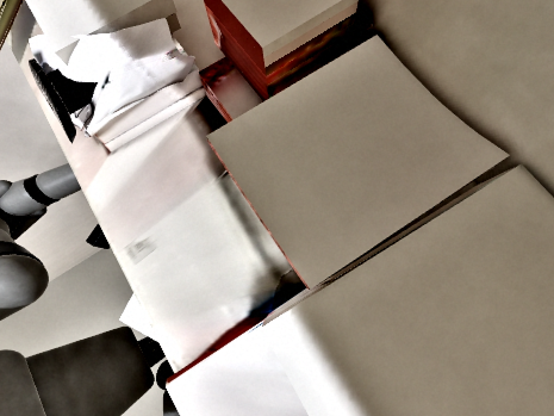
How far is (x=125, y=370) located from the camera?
0.410 meters

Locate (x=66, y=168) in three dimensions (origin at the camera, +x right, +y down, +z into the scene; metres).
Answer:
(-0.447, -0.076, 0.432)

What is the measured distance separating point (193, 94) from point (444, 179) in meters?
0.336

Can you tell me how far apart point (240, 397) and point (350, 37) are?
1.459 feet

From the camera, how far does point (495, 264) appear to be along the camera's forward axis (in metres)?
0.201

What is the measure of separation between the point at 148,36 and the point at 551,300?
1.564 ft

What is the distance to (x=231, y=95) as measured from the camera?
0.315 meters

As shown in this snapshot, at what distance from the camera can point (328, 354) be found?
0.170 meters

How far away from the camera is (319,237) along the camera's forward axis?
20.2 cm

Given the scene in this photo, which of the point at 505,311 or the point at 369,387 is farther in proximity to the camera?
the point at 505,311

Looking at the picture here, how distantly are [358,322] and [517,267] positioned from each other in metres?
0.142

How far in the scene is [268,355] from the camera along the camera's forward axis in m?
0.231

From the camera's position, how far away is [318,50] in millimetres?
293

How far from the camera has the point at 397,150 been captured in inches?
9.35

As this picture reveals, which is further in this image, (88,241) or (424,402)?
(88,241)

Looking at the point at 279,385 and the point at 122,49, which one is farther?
the point at 122,49

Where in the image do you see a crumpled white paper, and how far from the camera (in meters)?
[132,61], 0.283 meters

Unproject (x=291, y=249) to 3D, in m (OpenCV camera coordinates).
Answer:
(0.010, 0.041, 0.198)
